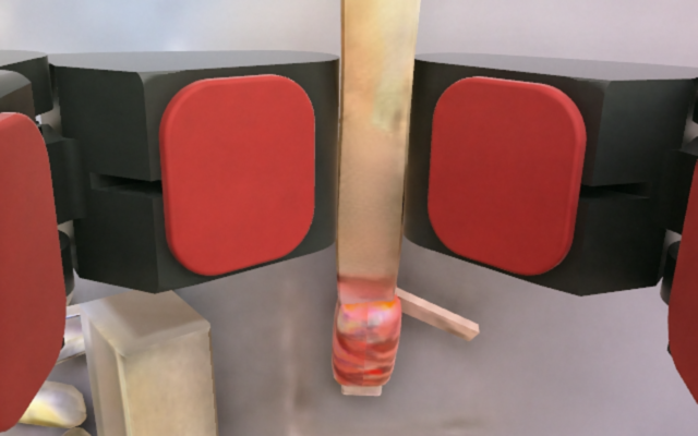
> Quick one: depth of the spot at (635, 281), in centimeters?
That's 12.2 cm.
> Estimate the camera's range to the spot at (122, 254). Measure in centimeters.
About 11.7 cm from the camera.
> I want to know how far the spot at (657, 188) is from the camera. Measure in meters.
It's 0.117 m away.
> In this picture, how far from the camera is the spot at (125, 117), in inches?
Estimated at 4.3 in.
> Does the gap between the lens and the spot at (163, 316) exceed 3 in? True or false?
True
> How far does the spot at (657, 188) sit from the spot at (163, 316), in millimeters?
Best guess: 132 mm.
